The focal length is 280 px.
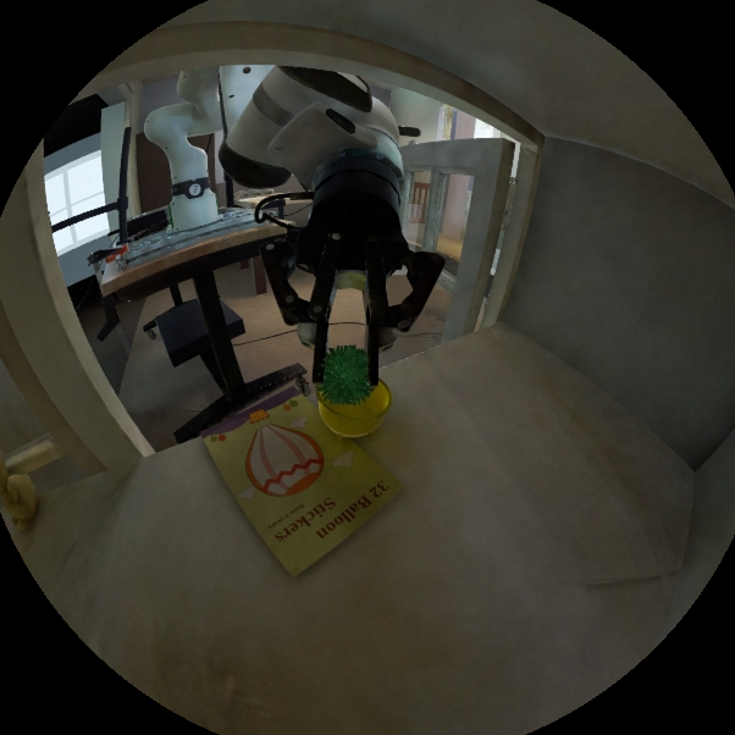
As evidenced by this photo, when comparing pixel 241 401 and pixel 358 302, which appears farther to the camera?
pixel 358 302

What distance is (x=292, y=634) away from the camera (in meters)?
0.102

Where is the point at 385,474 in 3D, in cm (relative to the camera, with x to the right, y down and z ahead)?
(1.3, 7.9, 19.5)

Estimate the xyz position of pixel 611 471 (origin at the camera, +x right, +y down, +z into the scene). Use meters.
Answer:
(0.243, 0.106, 0.185)

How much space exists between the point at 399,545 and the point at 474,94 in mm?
375

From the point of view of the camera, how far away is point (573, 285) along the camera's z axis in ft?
0.934

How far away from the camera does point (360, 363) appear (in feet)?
0.526

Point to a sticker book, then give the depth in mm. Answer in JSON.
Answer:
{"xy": [260, 447], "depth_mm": 204}

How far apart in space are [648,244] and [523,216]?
177 mm

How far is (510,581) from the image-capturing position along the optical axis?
127mm

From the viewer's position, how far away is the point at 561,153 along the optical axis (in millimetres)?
216

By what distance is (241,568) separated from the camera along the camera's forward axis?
131mm

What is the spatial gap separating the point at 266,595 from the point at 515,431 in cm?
24.5

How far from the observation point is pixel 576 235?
9.98 inches

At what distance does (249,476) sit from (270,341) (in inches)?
57.03

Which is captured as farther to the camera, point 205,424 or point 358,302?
point 358,302

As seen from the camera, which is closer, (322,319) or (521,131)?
(322,319)

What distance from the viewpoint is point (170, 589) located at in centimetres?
10.6

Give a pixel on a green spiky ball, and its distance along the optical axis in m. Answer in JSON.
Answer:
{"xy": [343, 369], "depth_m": 0.157}
